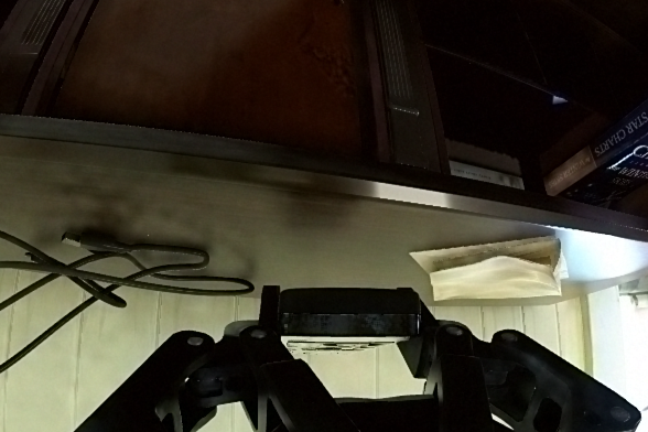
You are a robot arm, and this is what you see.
horizontal and vertical TCP correction for the cable near (103, 243) (millimeters; positive means left and down) = [+131, -7]
alignment offset from the gripper axis to the dark blue book near (625, 170) (millimeters; positive means left and down) = [-311, -48]
the white folded paper near (496, 276) L/R of the jaws = right
the cable near (103, 243) ahead of fingertips along the tool axis (millimeters) = 69
approach-axis distance from the gripper tips to the dark blue book near (625, 170) (millimeters) = 140
sensor-to-white folded paper near (496, 276) distance (millimeters) = 294
